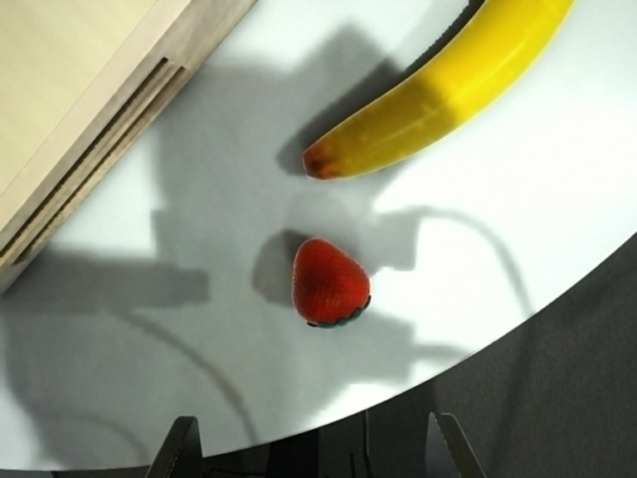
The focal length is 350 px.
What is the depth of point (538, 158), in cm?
20.1
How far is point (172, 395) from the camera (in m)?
0.246
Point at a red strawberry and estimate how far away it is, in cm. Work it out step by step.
Position in the image: (325, 304)
Opposite edges: (295, 256), (357, 318)
Apparent span = √((357 - 295)² + (318 - 256)²) = 88 px
Physical span ≈ 4.6 cm
Distance from the camera = focal length · physical span / apparent span = 350 · 4.6 / 88 = 18.3 cm
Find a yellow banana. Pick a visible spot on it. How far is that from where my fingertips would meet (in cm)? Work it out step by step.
Where the fingertips would meet: at (315, 419), depth ≈ 11.8 cm
Yellow banana: at (515, 49), depth ≈ 15.2 cm
Ahead = object depth - fingertip depth = 15.2 - 11.8 = 3.4 cm
Right of the fingertips ≈ 8.6 cm
Down from the fingertips ≈ -14.2 cm
Total distance = √(ahead² + right² + down²) = √(3.4² + 8.6² + (-14.2)²) = 16.9 cm
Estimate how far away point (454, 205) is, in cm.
20.9
